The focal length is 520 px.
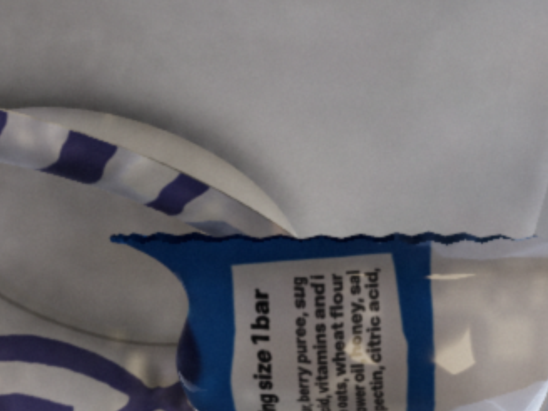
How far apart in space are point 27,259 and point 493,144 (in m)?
0.134

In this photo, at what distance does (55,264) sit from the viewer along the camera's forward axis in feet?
0.545

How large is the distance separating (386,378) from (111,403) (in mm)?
150

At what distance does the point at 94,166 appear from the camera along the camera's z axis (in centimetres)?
8.1

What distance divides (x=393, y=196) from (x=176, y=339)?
9.9 cm

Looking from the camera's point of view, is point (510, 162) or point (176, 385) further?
point (176, 385)

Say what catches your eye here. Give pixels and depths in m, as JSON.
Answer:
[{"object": "snack bar wrapper", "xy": [313, 338], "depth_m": 0.059}]

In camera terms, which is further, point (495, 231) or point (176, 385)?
point (176, 385)

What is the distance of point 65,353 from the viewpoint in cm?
18.9

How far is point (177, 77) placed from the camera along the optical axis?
0.366 ft

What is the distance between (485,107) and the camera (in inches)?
4.06

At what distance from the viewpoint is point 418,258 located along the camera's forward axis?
5.4cm

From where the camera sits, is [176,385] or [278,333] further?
[176,385]

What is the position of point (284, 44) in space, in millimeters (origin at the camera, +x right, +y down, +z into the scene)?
(2, -32, 101)

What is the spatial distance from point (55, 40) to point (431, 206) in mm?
92

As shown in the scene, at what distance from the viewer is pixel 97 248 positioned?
157 millimetres

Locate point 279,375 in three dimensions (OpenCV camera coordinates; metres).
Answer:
(0.001, 0.018, 0.061)

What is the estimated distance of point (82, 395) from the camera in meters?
0.188
